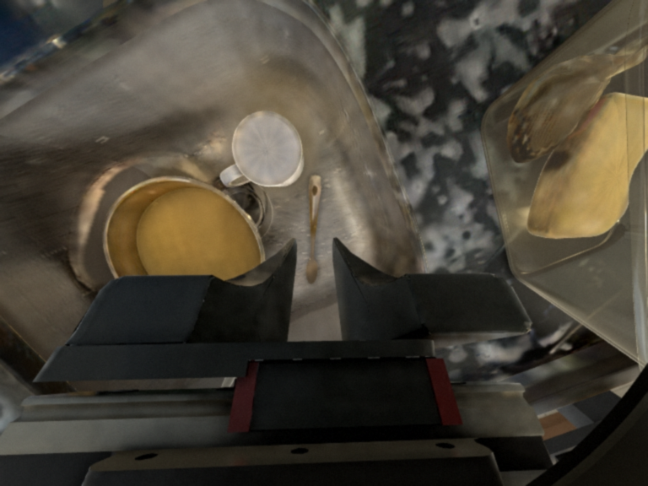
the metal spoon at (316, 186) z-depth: 0.318 m
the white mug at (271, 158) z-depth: 0.233 m
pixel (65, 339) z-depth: 0.229 m
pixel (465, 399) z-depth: 0.033 m
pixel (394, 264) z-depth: 0.258 m
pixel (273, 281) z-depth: 0.082 m
